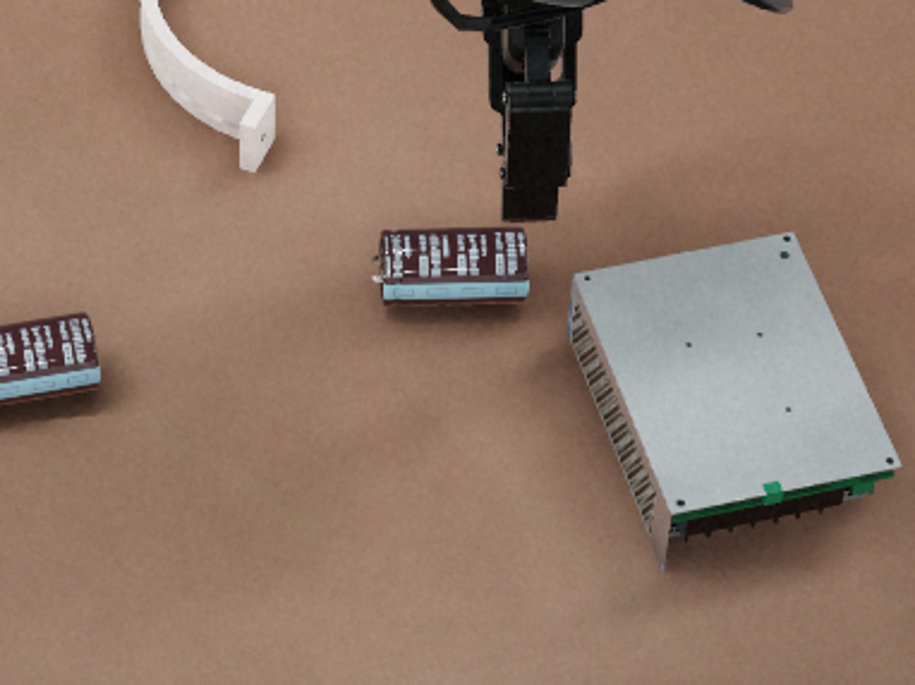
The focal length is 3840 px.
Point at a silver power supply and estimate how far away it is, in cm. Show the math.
Pixel: (791, 415)
Edge pixels: (606, 430), (840, 337)
Size in pixels = √((840 − 606)² + (430 − 337)²) = 252 px
True size ≈ 10.2 cm
Depth = focal length × true size / size in pixels = 3840 × 10.2 / 252 = 155.4 cm
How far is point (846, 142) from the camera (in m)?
1.69
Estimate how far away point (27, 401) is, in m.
1.59
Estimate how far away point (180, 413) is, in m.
1.59
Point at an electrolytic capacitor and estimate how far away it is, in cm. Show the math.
Pixel: (15, 370)
Edge pixels: (10, 323), (23, 402)
Size in pixels = √((23 − 10)² + (402 − 323)²) = 80 px
True size ≈ 3.3 cm
Depth = focal length × true size / size in pixels = 3840 × 3.3 / 80 = 158.4 cm
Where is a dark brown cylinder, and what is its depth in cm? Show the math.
Pixel: (468, 262)
Edge pixels: (378, 268), (528, 264)
Size in pixels = √((528 − 378)² + (268 − 264)²) = 150 px
True size ≈ 6.3 cm
Depth = focal length × true size / size in pixels = 3840 × 6.3 / 150 = 161.3 cm
